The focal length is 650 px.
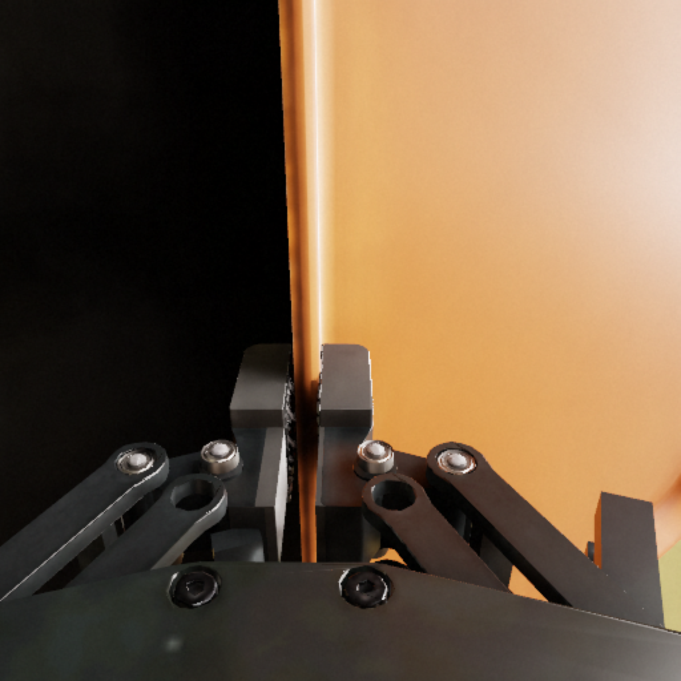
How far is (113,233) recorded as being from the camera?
11.5 cm

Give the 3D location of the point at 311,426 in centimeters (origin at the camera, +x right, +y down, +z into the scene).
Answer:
(-0.4, 1.3, 10.2)

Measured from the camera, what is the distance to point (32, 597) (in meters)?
0.06

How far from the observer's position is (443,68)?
0.10m

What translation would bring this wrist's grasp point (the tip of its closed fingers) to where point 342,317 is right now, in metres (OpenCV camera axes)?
(0.006, -0.012, 0.003)

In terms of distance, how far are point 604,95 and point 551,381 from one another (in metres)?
0.07

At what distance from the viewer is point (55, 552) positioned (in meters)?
0.07

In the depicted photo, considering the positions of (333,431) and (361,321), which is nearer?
(333,431)

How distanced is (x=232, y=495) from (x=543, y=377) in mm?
111

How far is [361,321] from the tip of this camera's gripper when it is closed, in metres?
0.02

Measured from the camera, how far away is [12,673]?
5.4 cm

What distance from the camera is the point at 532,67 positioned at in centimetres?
11.8

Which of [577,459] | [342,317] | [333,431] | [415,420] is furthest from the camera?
[577,459]

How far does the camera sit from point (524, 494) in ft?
0.63

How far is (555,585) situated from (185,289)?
8.8 cm

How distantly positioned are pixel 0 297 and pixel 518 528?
0.09 m

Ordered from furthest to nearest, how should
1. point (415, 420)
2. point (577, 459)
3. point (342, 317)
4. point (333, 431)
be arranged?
point (577, 459) > point (415, 420) > point (342, 317) > point (333, 431)

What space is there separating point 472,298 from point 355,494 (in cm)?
6.7

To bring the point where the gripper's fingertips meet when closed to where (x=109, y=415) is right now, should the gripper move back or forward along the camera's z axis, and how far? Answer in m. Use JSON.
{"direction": "forward", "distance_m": 0.018}

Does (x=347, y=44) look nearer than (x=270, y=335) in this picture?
Yes

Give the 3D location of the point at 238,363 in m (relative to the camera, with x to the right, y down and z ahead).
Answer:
(-0.022, 0.005, 0.144)

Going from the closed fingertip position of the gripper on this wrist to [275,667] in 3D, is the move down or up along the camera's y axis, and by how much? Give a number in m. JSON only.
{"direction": "down", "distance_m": 0.020}

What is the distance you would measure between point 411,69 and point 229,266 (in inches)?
2.08

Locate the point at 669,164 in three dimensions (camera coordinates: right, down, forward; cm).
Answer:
(8.3, -4.4, 16.4)

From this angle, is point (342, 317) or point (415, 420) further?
point (415, 420)

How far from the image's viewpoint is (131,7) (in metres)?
0.10

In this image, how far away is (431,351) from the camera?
0.443 ft
